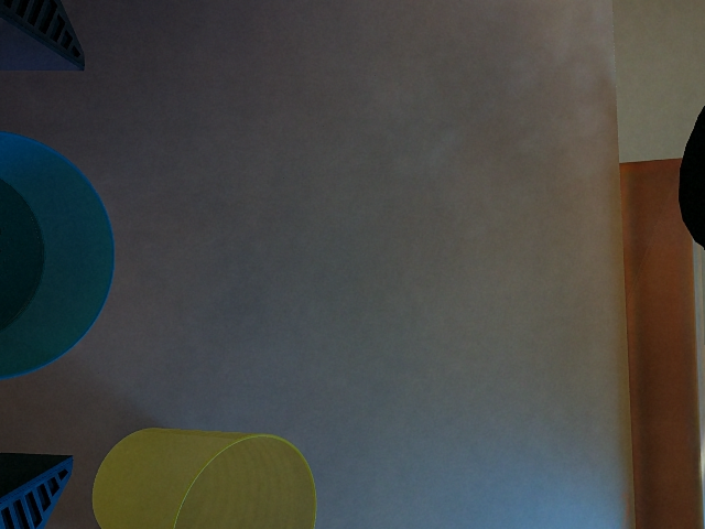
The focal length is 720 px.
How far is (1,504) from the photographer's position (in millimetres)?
149

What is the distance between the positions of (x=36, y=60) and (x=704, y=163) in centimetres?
19.8

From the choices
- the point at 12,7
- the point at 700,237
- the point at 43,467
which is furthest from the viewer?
the point at 700,237

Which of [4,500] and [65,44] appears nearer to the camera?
[4,500]

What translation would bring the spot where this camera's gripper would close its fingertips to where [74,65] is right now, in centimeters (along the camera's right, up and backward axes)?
(1.3, 4.8, 2.5)

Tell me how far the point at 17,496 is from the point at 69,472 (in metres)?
0.02

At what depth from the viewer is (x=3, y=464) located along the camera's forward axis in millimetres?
172

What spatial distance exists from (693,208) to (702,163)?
1.5cm

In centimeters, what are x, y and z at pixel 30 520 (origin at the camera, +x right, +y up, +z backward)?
(-7.2, -5.7, -16.0)

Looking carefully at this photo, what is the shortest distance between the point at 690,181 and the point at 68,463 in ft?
0.67

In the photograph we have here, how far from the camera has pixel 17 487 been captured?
0.509 feet

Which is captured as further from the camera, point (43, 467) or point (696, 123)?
point (696, 123)

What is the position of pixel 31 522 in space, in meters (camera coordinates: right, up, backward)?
(-0.072, -0.058, -0.161)

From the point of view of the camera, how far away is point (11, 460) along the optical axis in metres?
0.17

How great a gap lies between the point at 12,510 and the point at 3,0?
0.347ft

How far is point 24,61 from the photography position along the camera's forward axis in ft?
0.57

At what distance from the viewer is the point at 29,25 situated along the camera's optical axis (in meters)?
0.15

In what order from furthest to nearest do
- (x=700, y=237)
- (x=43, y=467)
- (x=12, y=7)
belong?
(x=700, y=237), (x=43, y=467), (x=12, y=7)

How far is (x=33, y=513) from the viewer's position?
0.16m

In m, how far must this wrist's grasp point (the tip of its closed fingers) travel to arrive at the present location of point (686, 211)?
0.19

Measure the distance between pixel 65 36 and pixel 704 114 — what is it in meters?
0.19

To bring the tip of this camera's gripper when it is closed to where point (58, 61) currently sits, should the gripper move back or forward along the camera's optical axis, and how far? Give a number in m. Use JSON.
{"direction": "back", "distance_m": 0.028}

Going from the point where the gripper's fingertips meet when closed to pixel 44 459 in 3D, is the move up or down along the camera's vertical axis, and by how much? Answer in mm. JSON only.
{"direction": "down", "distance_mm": 48}

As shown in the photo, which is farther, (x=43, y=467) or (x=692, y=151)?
(x=692, y=151)

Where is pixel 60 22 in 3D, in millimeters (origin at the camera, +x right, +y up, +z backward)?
(-69, 57, -171)

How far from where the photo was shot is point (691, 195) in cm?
23.4

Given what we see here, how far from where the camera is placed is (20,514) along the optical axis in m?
0.16
